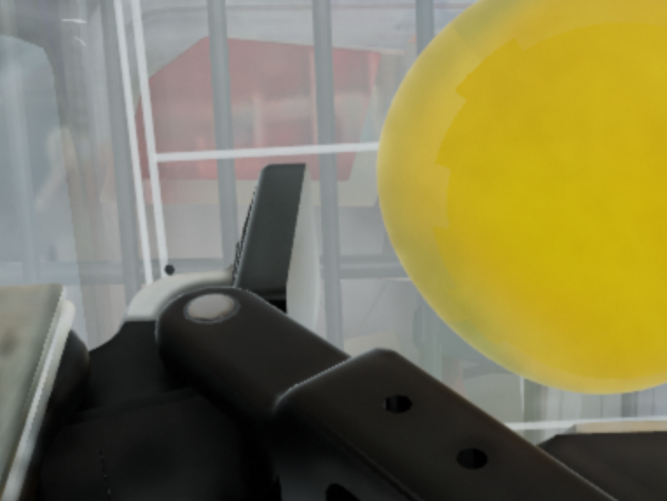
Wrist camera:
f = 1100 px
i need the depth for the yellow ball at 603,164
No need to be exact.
Approximately 14 centimeters.
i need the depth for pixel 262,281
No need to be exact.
Approximately 12 centimeters.
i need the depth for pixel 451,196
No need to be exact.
Approximately 15 centimeters.
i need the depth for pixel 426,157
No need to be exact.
Approximately 15 centimeters.
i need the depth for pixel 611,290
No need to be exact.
Approximately 15 centimeters.
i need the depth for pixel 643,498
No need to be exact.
Approximately 9 centimeters.
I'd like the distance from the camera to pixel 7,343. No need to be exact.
Approximately 11 centimeters.
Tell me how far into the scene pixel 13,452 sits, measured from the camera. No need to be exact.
Approximately 9 centimeters.
